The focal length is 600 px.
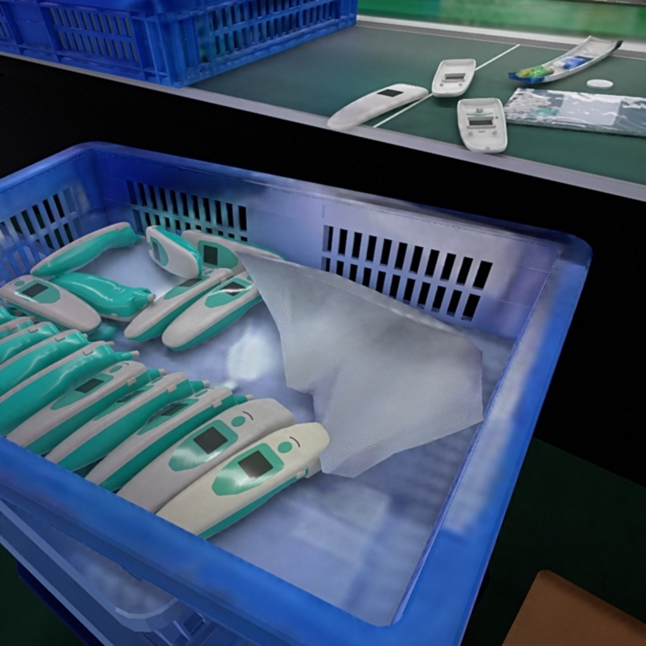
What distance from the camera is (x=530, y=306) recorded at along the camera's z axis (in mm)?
554

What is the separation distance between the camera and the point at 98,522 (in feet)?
1.023

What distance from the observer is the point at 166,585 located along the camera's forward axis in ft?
0.977

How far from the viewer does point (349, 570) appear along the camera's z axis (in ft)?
1.291

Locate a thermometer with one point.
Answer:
[16, 292]

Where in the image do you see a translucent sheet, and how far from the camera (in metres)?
(367,411), 0.475 metres

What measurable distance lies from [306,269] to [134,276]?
0.210 metres

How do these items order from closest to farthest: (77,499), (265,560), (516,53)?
1. (77,499)
2. (265,560)
3. (516,53)

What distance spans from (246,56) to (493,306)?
1.479ft

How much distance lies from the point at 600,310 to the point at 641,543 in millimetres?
442

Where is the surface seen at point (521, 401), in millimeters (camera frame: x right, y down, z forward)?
(123, 49, 370)

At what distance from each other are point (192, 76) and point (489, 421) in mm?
540

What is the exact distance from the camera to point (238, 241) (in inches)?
26.18

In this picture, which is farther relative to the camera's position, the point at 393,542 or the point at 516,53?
the point at 516,53

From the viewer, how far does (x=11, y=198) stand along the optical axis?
0.663 m

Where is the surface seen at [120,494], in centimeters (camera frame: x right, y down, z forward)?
(-14.3, 12.1, 42.1)

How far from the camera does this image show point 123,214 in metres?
0.762

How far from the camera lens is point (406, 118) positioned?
1.892 feet

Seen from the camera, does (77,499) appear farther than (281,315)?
No
